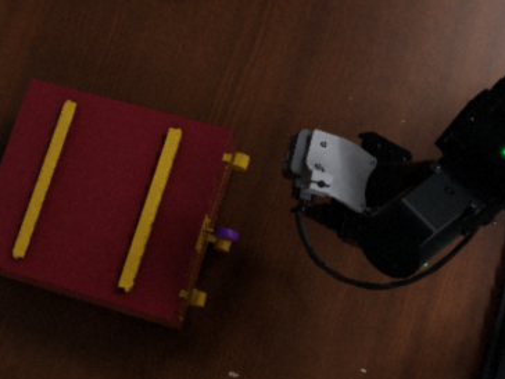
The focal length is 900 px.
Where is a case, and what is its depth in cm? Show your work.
Pixel: (82, 224)
Endpoints: (83, 301), (142, 107)
Apparent size = √((142 − 83)² + (301 − 107)²) = 203 px
Actual size ≈ 21.6 cm
Depth = focal length × actual size ÷ apparent size = 900 × 21.6 ÷ 203 = 95.8 cm
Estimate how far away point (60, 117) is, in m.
0.961
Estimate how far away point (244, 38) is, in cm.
104.9
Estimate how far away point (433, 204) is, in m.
0.686
